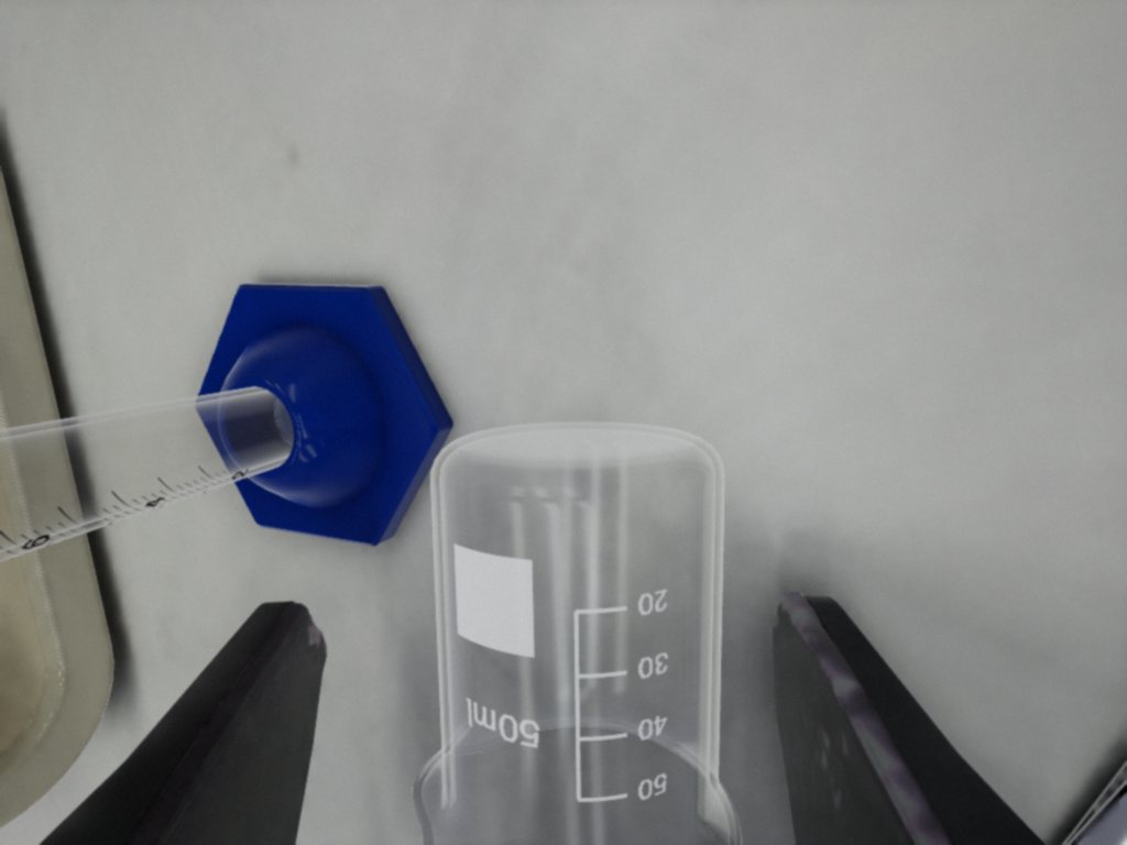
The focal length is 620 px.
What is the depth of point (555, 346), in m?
0.11
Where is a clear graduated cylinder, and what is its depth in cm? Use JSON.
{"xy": [317, 465], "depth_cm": 11.2}
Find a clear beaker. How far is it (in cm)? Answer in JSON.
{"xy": [538, 608], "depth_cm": 7.2}
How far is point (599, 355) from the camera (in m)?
0.11
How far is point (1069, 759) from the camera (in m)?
0.10
